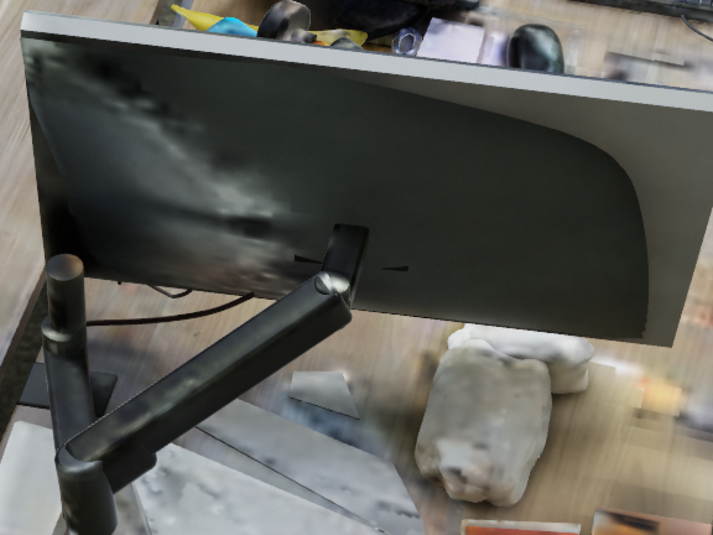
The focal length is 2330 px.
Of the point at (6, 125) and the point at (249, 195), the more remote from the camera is the point at (6, 125).
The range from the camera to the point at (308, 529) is 8 feet.
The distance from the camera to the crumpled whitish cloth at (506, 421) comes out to 8 feet.
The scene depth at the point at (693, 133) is 7 feet.
